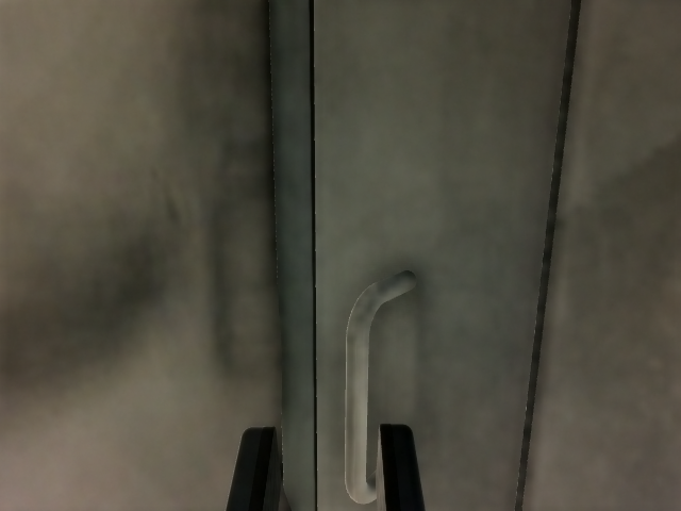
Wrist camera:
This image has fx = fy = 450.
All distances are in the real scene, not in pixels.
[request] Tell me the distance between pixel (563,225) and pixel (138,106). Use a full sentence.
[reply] In the real scene, pixel (563,225) and pixel (138,106) are separated by 11.6 centimeters, point to point.
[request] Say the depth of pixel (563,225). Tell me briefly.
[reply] Along the camera's viewing axis, pixel (563,225) is 11.4 centimeters out.
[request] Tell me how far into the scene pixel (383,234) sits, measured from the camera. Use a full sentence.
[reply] From where the picture was taken, pixel (383,234) is about 14.4 centimeters away.
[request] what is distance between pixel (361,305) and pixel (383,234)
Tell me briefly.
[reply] Going straight from pixel (361,305) to pixel (383,234) covers 3.1 centimeters.
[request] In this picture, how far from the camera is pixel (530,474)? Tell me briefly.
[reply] The camera depth at pixel (530,474) is 13.1 centimeters.
